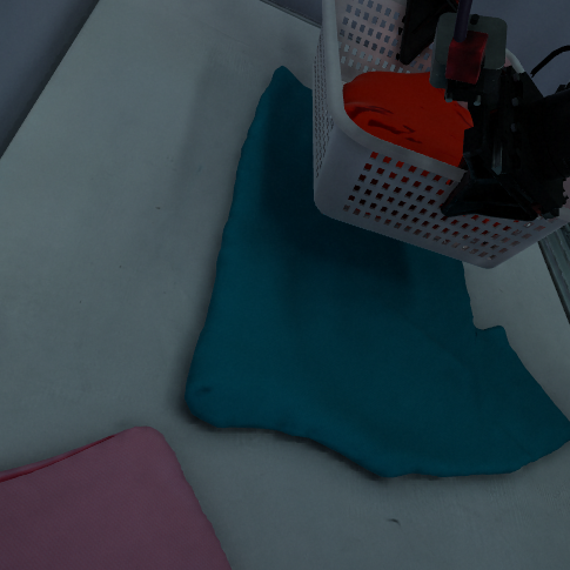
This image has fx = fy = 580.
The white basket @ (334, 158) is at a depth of 47.7 cm.
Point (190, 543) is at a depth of 34.5 cm.
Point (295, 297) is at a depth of 57.4 cm.
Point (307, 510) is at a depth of 44.0 cm.
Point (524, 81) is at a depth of 38.9 cm.
